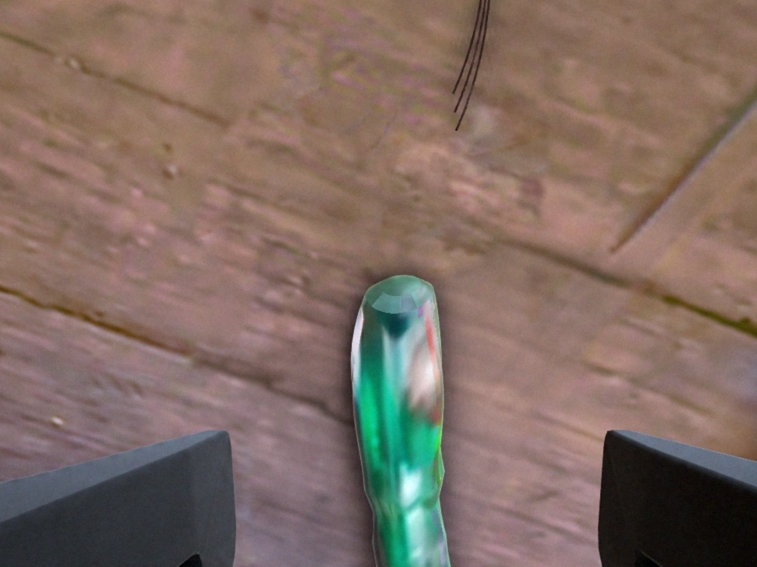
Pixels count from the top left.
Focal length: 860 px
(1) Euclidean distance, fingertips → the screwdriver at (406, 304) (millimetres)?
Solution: 83 mm.
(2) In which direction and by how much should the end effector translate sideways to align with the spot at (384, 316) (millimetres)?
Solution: 6 mm to the left.
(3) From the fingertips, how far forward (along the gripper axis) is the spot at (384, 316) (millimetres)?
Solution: 82 mm.
